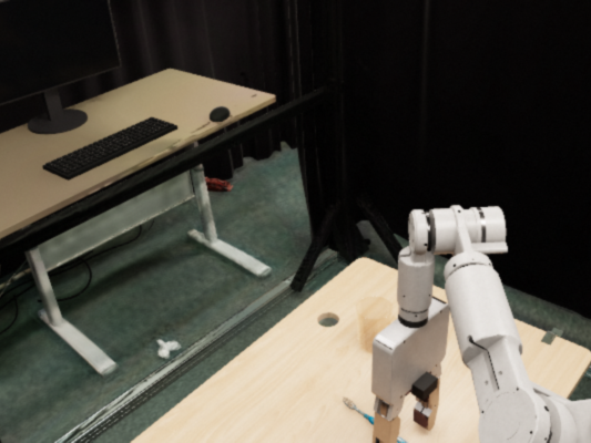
How far away does the spot at pixel (156, 136) sit from the point where this was shot (metres)? Reply in plain English. -> Looks like 2.15 m.
the spot at pixel (551, 143) further from lens than the spot at pixel (213, 285) -> no
Compute the depth of the spot at pixel (391, 349) in camera coordinates. Report lengths in metres. Reply in plain English. -> It's about 1.01 m away.
What margin of depth does the spot at pixel (515, 192) have over the spot at pixel (449, 338) (metres)? Reply in plain English. -> Estimated 0.99 m.
Estimate how far from the lens the spot at pixel (276, 254) is. Report lengths in metres. Reply in plain English. -> Roughly 2.88 m.
